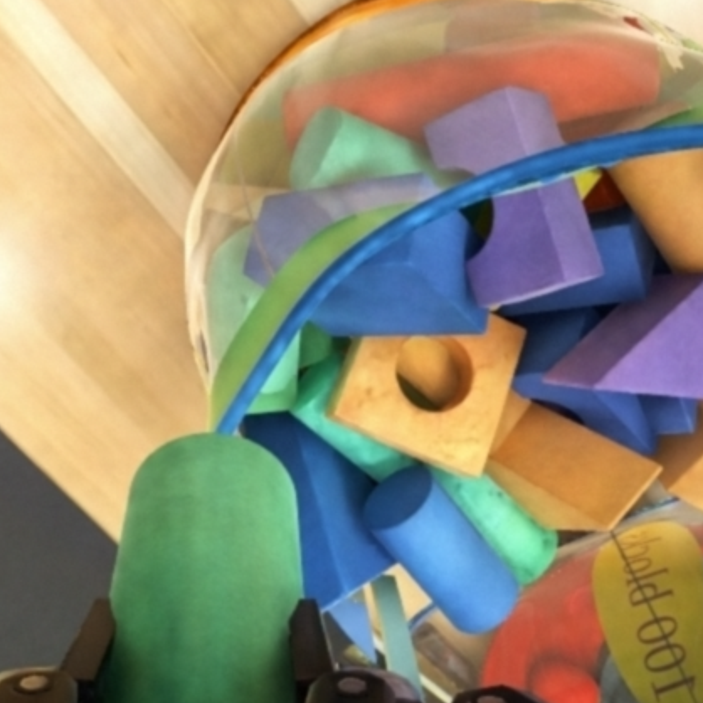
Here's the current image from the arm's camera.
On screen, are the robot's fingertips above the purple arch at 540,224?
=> No.
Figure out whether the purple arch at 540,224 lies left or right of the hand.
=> Right!
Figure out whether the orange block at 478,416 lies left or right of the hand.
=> Right!
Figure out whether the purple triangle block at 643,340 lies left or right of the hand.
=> Right!
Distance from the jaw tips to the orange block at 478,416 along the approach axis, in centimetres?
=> Close to 23.4 centimetres.
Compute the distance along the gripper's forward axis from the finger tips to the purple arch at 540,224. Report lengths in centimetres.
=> It's 15.8 centimetres.
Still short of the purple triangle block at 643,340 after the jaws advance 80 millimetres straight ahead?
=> yes
